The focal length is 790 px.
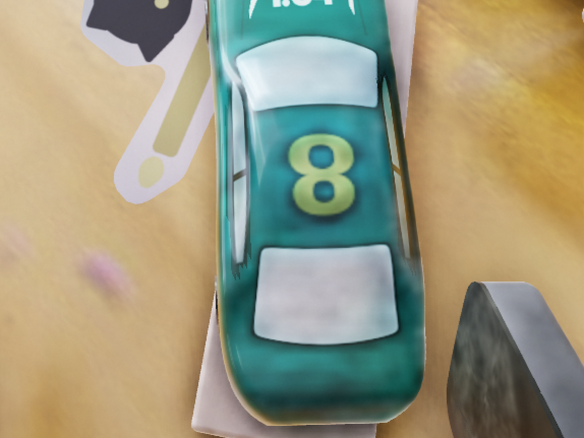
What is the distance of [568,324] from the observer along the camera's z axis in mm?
134

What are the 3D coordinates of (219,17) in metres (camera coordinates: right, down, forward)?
(-0.010, -0.029, 0.111)

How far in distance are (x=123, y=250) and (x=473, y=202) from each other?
59 millimetres

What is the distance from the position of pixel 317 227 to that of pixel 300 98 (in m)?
0.02

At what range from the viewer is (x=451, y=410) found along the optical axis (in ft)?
0.34

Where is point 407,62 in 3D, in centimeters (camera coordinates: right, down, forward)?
(1.8, -2.5, 12.7)

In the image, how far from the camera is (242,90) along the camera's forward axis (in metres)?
0.10

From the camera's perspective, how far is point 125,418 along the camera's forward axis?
0.12 m

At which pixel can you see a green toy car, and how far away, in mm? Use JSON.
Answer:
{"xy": [361, 349], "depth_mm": 101}

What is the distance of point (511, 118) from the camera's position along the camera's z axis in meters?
0.14

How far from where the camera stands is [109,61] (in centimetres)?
13.7

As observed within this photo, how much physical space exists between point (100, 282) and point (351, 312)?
0.05m

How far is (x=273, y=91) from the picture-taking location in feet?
0.34

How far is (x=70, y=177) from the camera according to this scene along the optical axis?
131 mm
